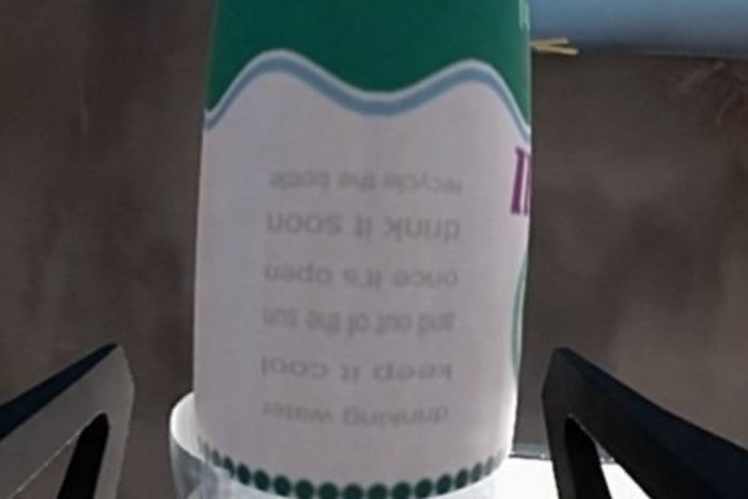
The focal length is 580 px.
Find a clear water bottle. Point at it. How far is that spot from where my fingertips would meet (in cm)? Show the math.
Where the fingertips would meet: at (336, 373), depth ≈ 11.6 cm
Clear water bottle: at (370, 41), depth ≈ 7.4 cm
Forward = object depth - fingertip depth = 7.4 - 11.6 = -4.2 cm
Right of the fingertips ≈ 0.5 cm
Down from the fingertips ≈ -5.4 cm
Distance = √(forward² + right² + down²) = √((-4.2)² + 0.5² + (-5.4)²) = 6.9 cm
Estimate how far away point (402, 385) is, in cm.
7.5
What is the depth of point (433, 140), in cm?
7.6
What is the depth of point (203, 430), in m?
0.088
